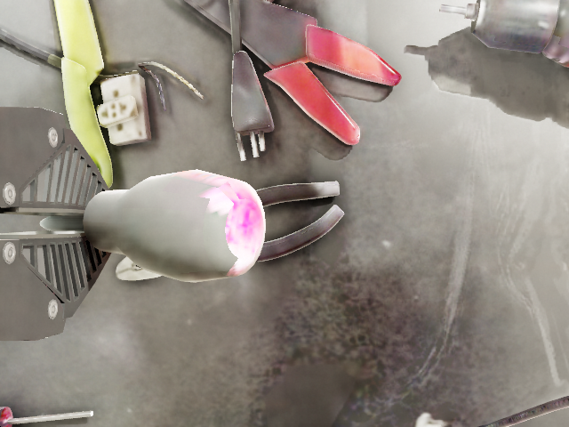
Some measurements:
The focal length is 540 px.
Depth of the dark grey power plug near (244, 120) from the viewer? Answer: Roughly 37.9 cm.
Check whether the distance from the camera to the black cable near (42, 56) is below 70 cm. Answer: Yes.
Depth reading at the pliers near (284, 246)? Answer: Roughly 38.3 cm.
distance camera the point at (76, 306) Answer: Roughly 16.9 cm.
